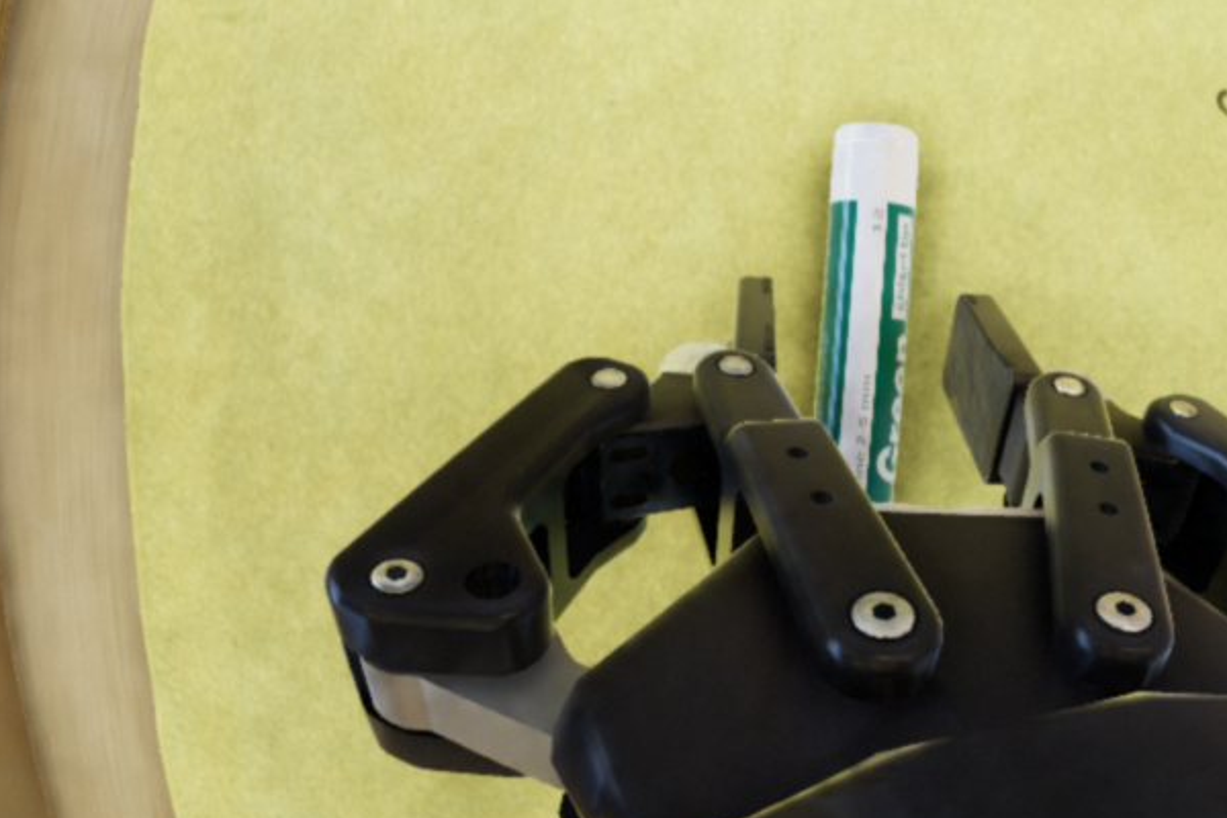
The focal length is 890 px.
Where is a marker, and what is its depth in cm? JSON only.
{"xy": [886, 170], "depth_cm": 17.6}
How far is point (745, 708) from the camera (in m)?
0.075
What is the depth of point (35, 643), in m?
0.193
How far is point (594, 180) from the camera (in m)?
0.193
